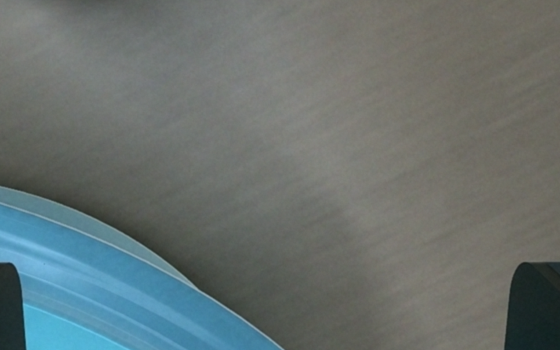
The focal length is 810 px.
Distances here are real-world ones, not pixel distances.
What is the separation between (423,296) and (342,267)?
0.03m

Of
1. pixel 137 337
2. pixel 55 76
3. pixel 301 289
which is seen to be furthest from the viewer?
pixel 301 289

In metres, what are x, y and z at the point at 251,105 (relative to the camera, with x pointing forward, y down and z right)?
(0.205, -0.018, -0.007)

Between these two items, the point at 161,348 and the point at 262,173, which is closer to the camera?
the point at 161,348

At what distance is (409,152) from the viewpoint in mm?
213

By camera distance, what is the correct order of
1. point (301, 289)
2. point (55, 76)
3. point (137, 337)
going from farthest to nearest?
point (301, 289) > point (55, 76) > point (137, 337)

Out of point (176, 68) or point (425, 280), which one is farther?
point (425, 280)

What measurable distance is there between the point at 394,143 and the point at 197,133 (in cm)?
5.1

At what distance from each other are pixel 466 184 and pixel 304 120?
47 millimetres

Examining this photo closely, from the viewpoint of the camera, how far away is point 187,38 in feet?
0.65

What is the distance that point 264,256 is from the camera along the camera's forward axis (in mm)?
220

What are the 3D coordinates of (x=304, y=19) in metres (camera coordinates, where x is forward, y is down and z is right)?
(0.199, -0.038, 0.006)

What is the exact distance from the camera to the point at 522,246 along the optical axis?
22.5 centimetres

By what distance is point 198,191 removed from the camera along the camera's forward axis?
212 mm

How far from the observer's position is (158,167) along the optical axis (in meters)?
0.21

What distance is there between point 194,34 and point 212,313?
0.301ft

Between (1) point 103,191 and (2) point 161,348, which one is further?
(1) point 103,191

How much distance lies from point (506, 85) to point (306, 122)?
0.169 feet

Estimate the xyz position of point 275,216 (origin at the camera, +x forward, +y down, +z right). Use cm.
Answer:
(21.6, 1.1, -0.1)

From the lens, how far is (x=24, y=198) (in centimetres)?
18.8

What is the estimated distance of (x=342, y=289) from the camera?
22.5 cm

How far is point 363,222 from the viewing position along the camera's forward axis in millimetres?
219

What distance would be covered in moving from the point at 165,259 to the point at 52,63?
0.06 meters
